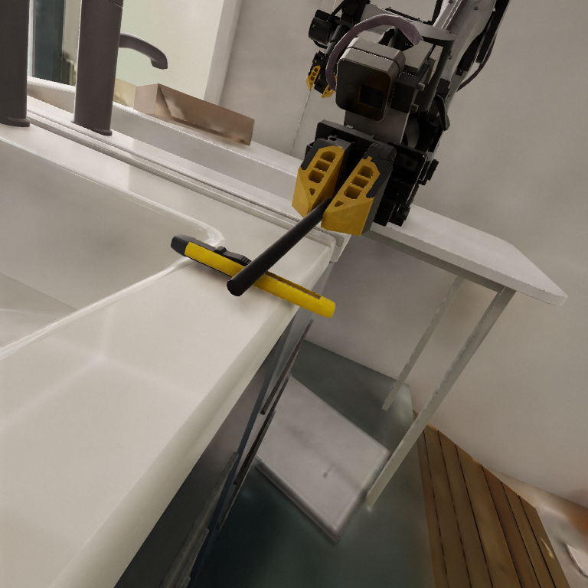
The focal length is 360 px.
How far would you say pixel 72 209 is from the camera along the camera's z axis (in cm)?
29.9

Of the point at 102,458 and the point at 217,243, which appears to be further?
the point at 217,243

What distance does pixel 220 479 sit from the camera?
41.3cm

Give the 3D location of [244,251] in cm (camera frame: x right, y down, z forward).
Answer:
(-3.6, -3.1, 26.2)

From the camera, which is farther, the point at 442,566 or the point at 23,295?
the point at 442,566

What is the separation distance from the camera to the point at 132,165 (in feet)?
1.22

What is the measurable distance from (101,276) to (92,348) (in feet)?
0.65

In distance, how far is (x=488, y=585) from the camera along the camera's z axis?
3.408 ft

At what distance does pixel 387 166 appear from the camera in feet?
0.92

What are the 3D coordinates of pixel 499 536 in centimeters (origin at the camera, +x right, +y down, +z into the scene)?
(71.2, 84.0, 125.4)

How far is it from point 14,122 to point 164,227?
21.5 cm

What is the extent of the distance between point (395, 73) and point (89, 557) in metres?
0.29

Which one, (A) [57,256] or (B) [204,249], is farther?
(A) [57,256]

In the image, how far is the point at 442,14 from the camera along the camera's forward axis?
0.45 metres

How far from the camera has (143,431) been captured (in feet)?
0.35

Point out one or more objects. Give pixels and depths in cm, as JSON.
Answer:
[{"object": "black pen", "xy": [317, 216], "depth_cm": 25.9}, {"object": "brown cardboard box", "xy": [229, 125], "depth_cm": 101.9}, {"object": "white slab", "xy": [320, 466], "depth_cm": 109.8}]

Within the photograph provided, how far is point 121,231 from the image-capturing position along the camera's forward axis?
0.964 feet

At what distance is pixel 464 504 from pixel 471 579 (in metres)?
0.27
